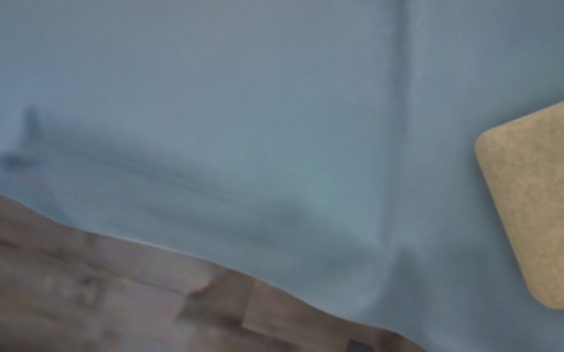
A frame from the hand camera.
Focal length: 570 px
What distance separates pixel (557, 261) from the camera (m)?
About 0.22 m.
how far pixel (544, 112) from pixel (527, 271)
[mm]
I get 63 mm.
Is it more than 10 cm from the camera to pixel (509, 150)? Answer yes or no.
yes
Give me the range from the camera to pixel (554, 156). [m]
The depth is 0.22 m.
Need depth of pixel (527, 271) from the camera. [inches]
9 in from the camera.
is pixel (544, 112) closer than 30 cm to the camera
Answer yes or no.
yes
